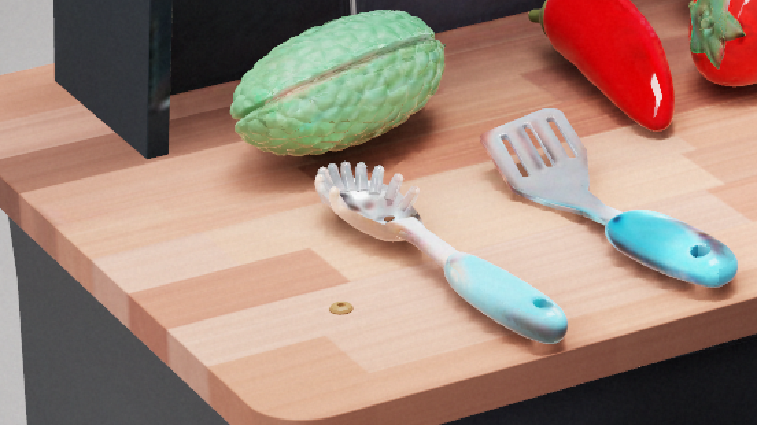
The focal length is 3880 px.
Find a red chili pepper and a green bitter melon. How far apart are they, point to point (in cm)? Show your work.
Red chili pepper: at (589, 11), depth ≈ 136.7 cm
Green bitter melon: at (322, 85), depth ≈ 128.5 cm
Difference across the image ≈ 9.0 cm
Depth difference = 136.7 - 128.5 = 8.2 cm
Straight-line distance = √(difference across the image² + depth difference²) = √(9.0² + 8.2²) = 12.2 cm
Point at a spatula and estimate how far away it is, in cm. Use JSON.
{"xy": [695, 257], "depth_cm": 122.7}
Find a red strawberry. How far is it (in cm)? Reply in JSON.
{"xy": [745, 22], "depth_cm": 134.8}
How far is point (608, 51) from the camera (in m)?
1.35
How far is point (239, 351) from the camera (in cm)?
118.7
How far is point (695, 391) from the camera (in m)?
1.24
